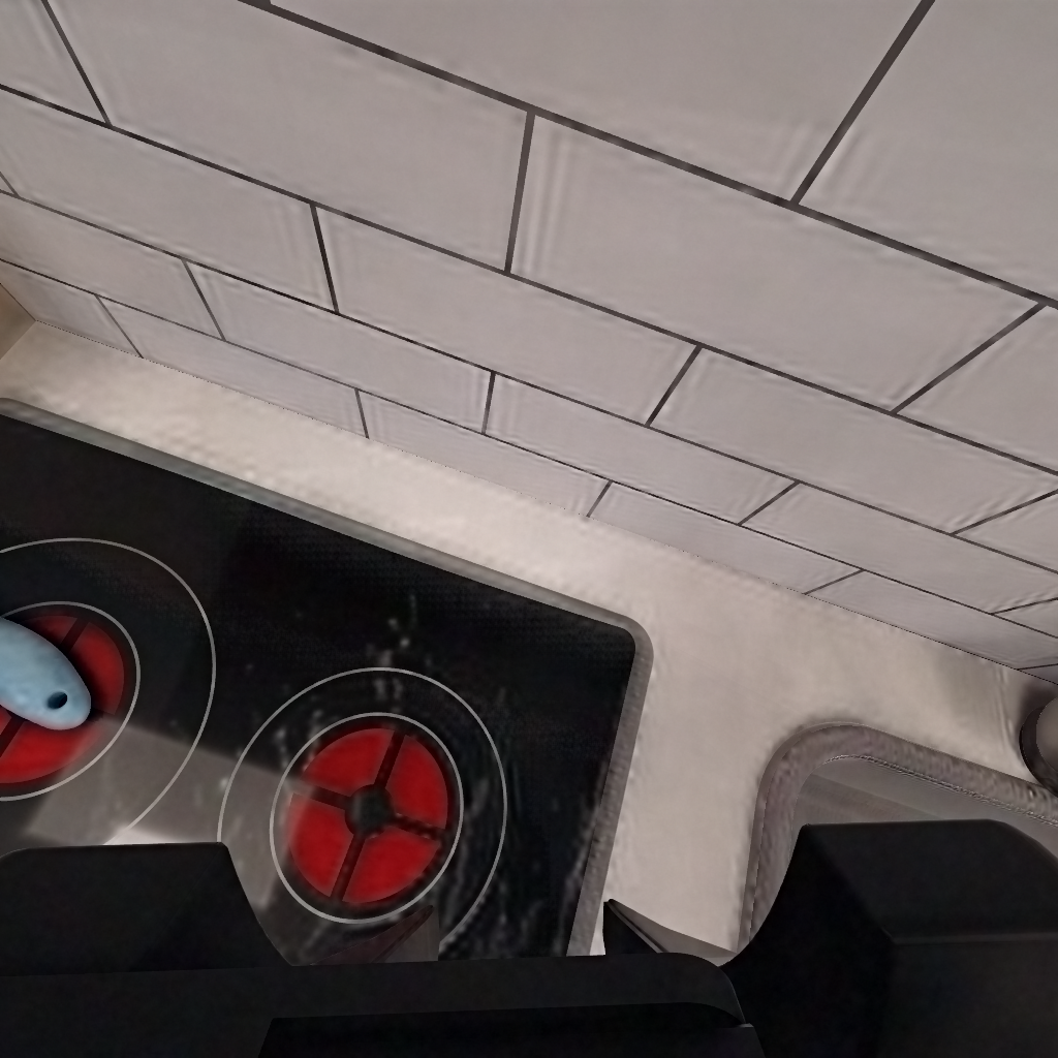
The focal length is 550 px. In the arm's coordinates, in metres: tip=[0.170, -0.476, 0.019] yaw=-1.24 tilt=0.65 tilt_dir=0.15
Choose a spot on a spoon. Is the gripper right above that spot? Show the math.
Spoon: at (41, 678)
Going straight down, the gripper lands at: (503, 879)
Offset right in the image: about -0.145 m
Offset up in the image: about 0.062 m
Image right, in the arm's axes = (cos(yaw), sin(yaw)) = (cos(-1.24), sin(-1.24)) = (0.325, -0.946)
Image up, in the arm's axes = (-sin(yaw), cos(yaw)) = (0.946, 0.325)
Move = offset right * image right + offset up * image up = -0.145 * (0.325, -0.946) + 0.062 * (0.946, 0.325) = (0.012, 0.157) m
Goal = tip + move = (0.170, -0.476) + (0.012, 0.157) = (0.182, -0.319) m
Length of the move = sqrt(0.012^2 + 0.157^2) = 0.157 m
Lined up (within 0.02 m)? 0.157 >= 0.02, so no
